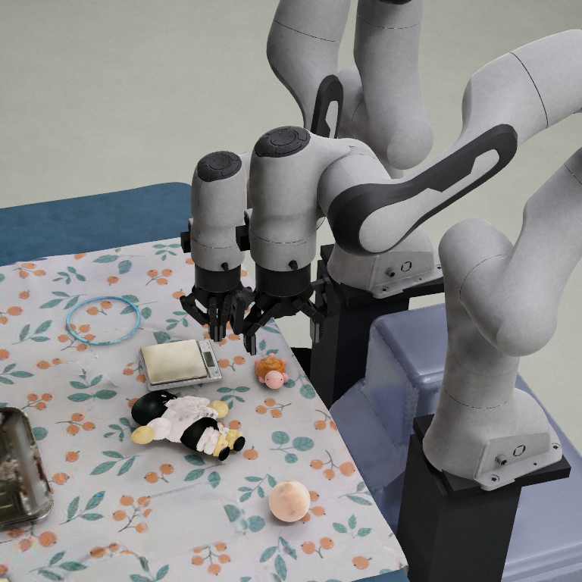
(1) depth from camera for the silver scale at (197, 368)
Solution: Around 2.16m.
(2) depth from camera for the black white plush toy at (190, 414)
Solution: Around 2.00m.
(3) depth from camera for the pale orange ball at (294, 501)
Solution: Around 1.88m.
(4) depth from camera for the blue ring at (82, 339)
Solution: Around 2.22m.
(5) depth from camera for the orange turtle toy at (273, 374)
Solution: Around 2.13m.
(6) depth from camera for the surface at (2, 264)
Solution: Around 2.40m.
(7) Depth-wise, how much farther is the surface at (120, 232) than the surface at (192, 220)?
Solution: Around 0.43m.
